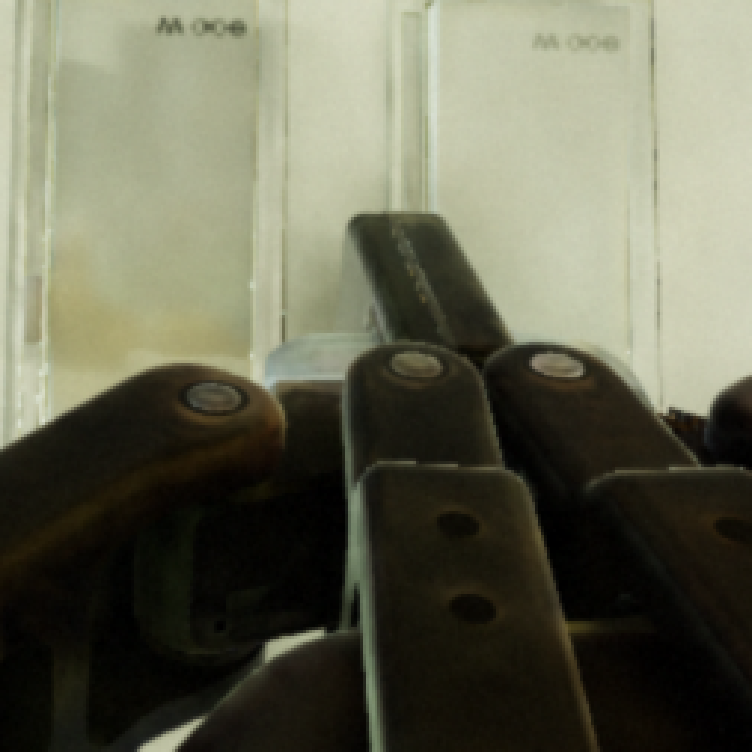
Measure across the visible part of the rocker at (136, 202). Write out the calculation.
Physical size: about 2.4 cm
Edge pixels: (53, 201), (252, 205)
Apparent size = sqrt((252 - 53)^2 + (205 - 201)^2) = 199 px
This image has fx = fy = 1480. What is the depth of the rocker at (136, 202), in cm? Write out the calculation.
Depth = focal length * physical size / apparent size = 1480 * 2.4 / 199 = 17.8 cm
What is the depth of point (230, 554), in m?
0.119
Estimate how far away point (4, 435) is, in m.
0.175
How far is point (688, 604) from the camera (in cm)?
9.3
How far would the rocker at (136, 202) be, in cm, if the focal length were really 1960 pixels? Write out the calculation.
Depth = focal length * physical size / apparent size = 1960 * 2.4 / 199 = 23.6 cm
